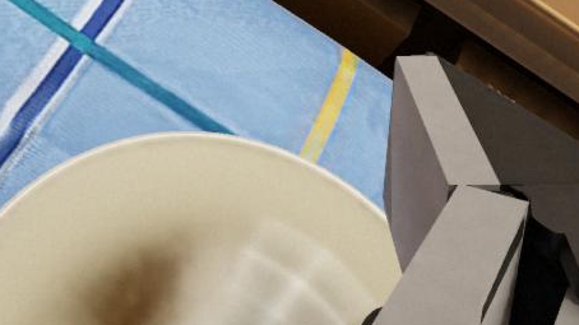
The gripper, to aim squarely at pixel column 70, row 235, must move in the image down.
The gripper's remaining advance to be level with pixel column 70, row 235 is 2.1 inches.
Aligning the TCP with pixel column 37, row 3 requires a shift to the left.
